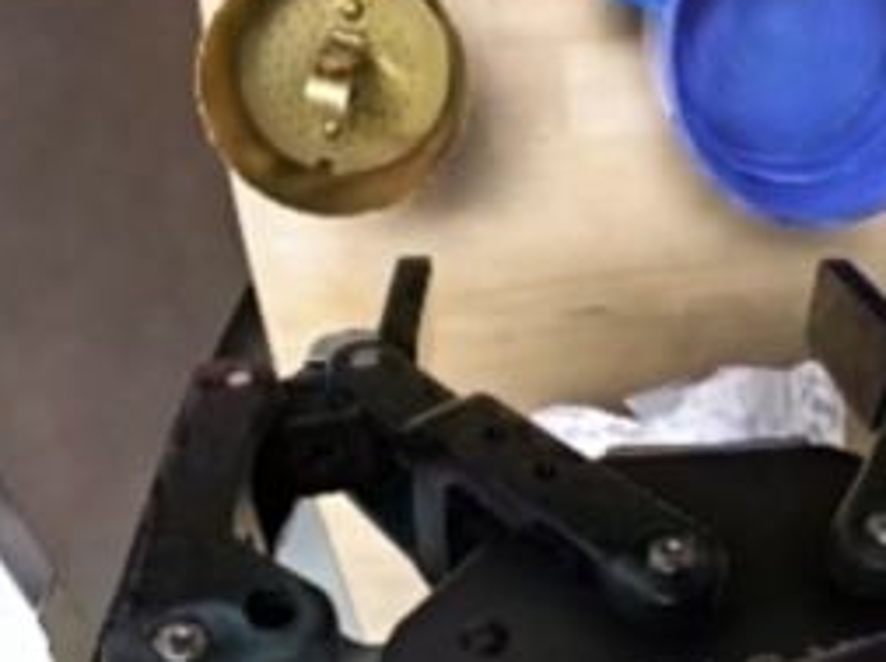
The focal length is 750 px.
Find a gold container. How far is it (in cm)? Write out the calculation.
Pixel: (229, 110)
Opposite edges: (196, 80), (469, 80)
Apparent size = 469 - 196 = 273 px
Actual size ~ 7.1 cm
Depth = focal length * actual size / apparent size = 750 * 7.1 / 273 = 19.5 cm
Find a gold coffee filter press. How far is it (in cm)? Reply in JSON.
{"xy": [355, 36], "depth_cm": 18.8}
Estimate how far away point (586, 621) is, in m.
0.07
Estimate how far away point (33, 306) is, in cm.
40.5
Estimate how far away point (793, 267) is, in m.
0.28
